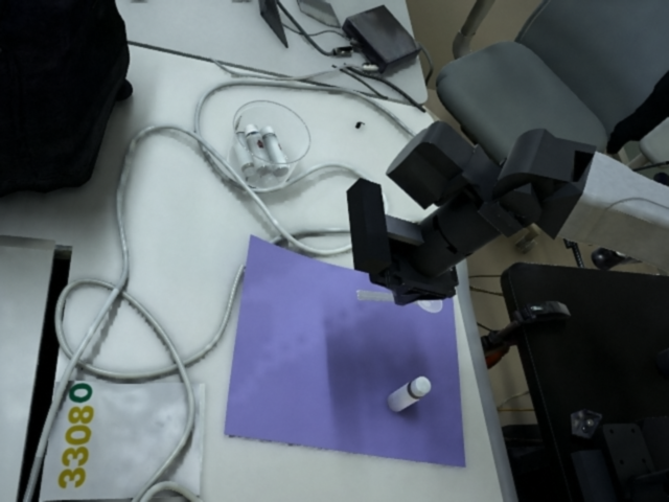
Input: Is the light grey cable seen at 346,90 more remote from the camera than the power strip cord seen at 141,495?
Output: Yes
Input: i need the depth for the flat grey slab seen at 321,16
Report lengths in millimetres.
Output: Around 1118mm
Input: How far back from the lens is the small bottle seen at 274,153 in millimetres?
Output: Around 851mm
Input: Could you tell me how far apart the power strip cord seen at 141,495 and the flat grey slab seen at 321,16 really are in millimetres?
Output: Around 884mm
Input: Looking at this photo, what's the depth of the spot at 316,128 in millimetres?
Output: Around 975mm
